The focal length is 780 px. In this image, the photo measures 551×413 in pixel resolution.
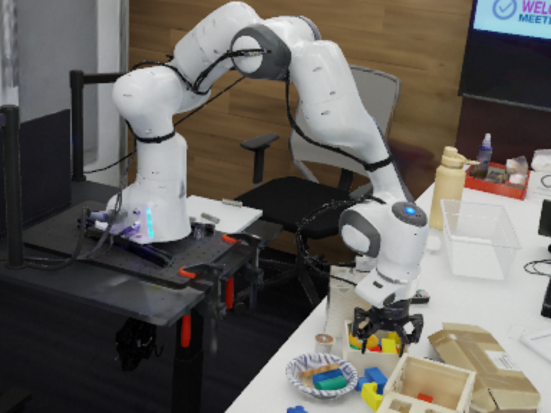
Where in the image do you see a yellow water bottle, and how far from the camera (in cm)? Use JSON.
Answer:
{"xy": [451, 185], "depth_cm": 244.7}

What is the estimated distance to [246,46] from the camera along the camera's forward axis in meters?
1.441

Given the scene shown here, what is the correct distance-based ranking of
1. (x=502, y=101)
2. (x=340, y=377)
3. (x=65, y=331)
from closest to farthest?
(x=340, y=377) < (x=502, y=101) < (x=65, y=331)

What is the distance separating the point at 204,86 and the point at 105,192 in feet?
2.162

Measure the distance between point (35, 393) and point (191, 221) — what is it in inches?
47.07

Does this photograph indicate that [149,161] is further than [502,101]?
No

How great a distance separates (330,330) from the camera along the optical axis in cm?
182.3

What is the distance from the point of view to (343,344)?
1761 mm

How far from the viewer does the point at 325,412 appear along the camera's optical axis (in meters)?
1.552

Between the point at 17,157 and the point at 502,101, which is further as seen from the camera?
the point at 502,101

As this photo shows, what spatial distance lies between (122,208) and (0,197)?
0.919ft

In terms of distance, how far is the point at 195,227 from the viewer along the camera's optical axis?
1909 millimetres

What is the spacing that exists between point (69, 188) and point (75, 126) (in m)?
0.236

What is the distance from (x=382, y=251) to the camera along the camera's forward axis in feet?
4.863

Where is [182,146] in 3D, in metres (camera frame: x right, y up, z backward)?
(-0.207, 0.133, -1.755)

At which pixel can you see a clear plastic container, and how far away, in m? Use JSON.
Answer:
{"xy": [475, 227], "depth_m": 2.459}

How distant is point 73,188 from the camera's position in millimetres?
2196

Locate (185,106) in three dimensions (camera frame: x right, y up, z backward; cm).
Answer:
(-19.8, 22.1, -173.7)

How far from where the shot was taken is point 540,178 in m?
2.820
